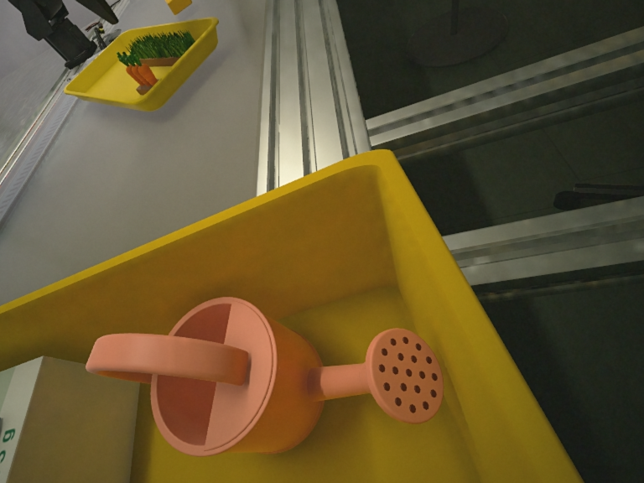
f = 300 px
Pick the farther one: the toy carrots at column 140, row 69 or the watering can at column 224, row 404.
toy carrots

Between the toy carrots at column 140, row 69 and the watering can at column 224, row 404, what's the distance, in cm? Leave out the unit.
39.9

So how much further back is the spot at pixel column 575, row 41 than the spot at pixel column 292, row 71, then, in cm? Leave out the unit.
93.3

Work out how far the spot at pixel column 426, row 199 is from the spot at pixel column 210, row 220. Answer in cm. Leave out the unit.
106.3

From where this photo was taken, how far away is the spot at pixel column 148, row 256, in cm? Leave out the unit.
9.7

